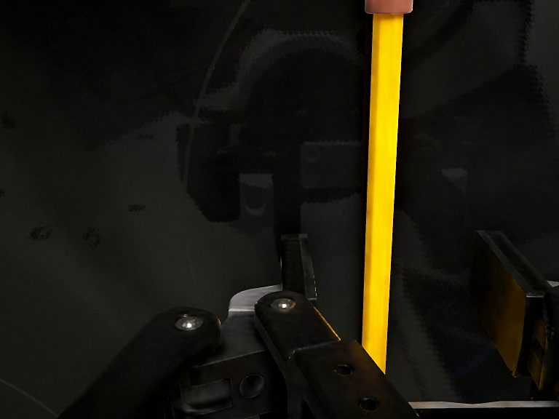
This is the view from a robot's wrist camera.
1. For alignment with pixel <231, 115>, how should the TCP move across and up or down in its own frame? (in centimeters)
left: 4 cm; up: 4 cm
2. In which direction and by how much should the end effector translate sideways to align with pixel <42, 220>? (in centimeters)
left: 10 cm
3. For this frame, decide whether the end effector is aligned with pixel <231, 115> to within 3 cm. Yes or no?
no
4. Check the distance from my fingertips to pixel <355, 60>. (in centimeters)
6 cm
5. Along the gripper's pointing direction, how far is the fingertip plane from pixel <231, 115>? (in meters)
0.01 m
